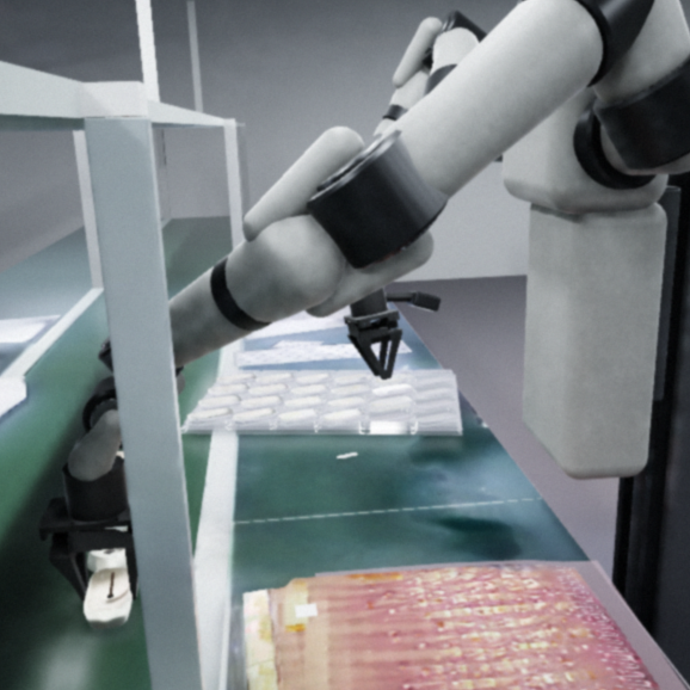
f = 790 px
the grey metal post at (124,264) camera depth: 475 millimeters
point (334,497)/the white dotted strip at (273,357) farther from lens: the white dotted strip at (273,357)
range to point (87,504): 733 millimeters
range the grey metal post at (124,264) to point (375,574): 470 millimeters
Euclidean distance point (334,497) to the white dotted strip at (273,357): 659 millimeters
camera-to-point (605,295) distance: 769 millimeters
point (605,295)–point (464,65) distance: 301 millimeters
